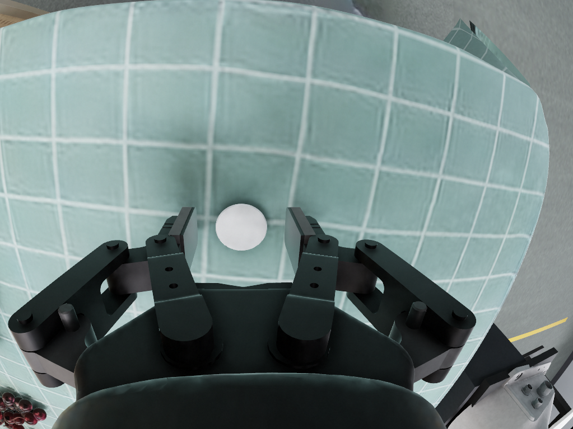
width of the round disc in scene: 2.8 centimetres.
distance camera to the round disc: 16.3 centimetres.
